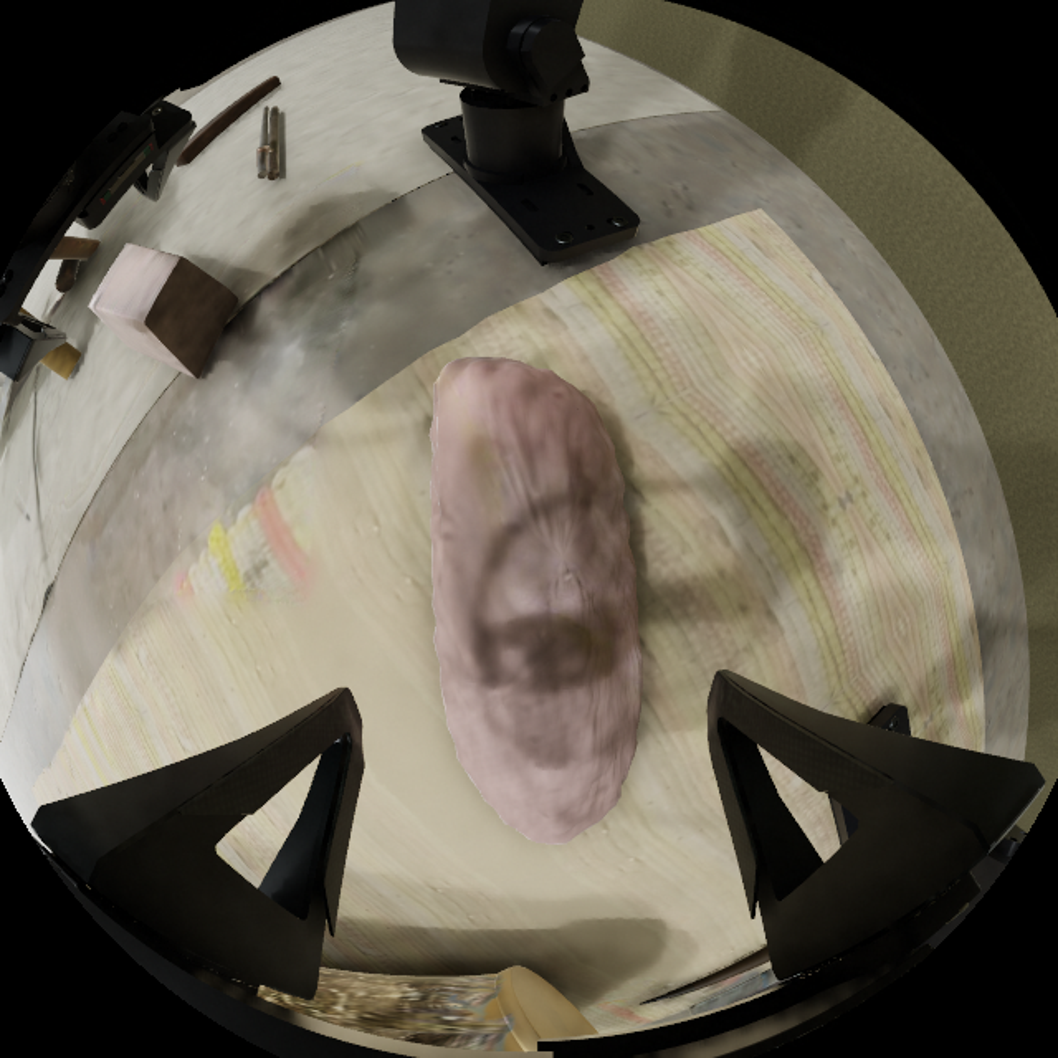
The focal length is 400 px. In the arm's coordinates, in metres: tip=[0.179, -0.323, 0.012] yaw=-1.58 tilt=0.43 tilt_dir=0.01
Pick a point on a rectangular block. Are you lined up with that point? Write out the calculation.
Rectangular block: at (177, 291)
Where the gripper would land: (531, 663)
Error right in the image ≈ -0.207 m
Error up in the image ≈ 0.204 m
Image right, in the arm's axes = (cos(yaw), sin(yaw)) = (cos(-1.58), sin(-1.58)) = (-0.009, -1.000)
Image up, in the arm's axes = (-sin(yaw), cos(yaw)) = (1.000, -0.009)
Move = error right × image right + error up × image up = -0.207 × (-0.009, -1.000) + 0.204 × (1.000, -0.009) = (0.206, 0.205) m
New position = tip + move = (0.179, -0.323) + (0.206, 0.205) = (0.385, -0.118) m
Length of the move = √(0.206² + 0.205²) = 0.291 m
Lined up (within 0.02 m)? 0.291 ≥ 0.02, so no
